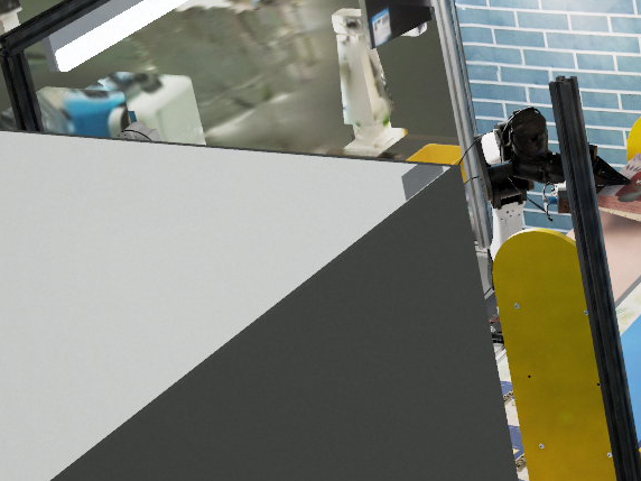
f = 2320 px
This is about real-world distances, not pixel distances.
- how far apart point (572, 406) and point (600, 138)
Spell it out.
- one hundred three centimetres
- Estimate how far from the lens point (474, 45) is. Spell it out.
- four hundred seventy-eight centimetres
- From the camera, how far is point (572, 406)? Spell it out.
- three hundred seventy-nine centimetres
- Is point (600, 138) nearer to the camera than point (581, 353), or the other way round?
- point (581, 353)
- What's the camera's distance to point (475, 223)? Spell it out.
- four hundred ninety-four centimetres
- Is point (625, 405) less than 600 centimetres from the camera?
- yep
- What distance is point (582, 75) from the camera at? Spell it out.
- four hundred sixty-five centimetres
